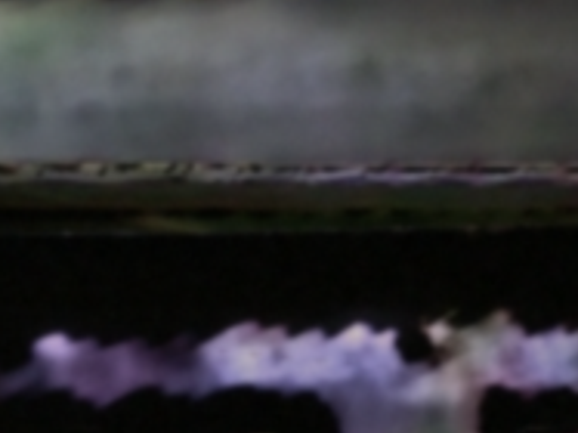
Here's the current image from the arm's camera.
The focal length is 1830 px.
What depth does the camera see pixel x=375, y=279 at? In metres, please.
0.187 metres from the camera.
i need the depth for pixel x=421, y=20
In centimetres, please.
19.0 centimetres or so.
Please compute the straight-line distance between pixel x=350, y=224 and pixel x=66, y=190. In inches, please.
It's about 1.2 inches.
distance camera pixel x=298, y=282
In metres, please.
It's 0.186 metres away.
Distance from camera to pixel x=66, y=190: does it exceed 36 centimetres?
No
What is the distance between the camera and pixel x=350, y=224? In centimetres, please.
About 19.4 centimetres from the camera.
